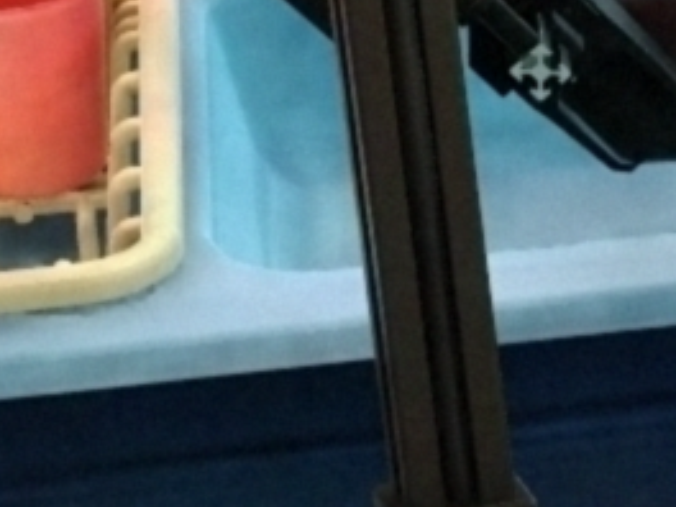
Query: What's the camera's distance to point (510, 482)?
Options: 6.03 meters | 2.83 meters | 1.32 meters
Result: 1.32 meters
Query: Point (226, 83) — depth?
Options: 3.92 meters | 2.57 meters | 1.10 meters | 1.68 meters
Result: 1.68 meters
Query: Give the depth of the red cup near (11, 134) relative to the camera.
Options: 7.46 meters | 3.51 meters | 1.66 meters
Result: 1.66 meters
Query: Tell me how far into the scene point (295, 216) sits, measured from the camera.
Options: 3.43 meters | 1.69 meters | 14.07 meters | 6.94 meters
Result: 1.69 meters
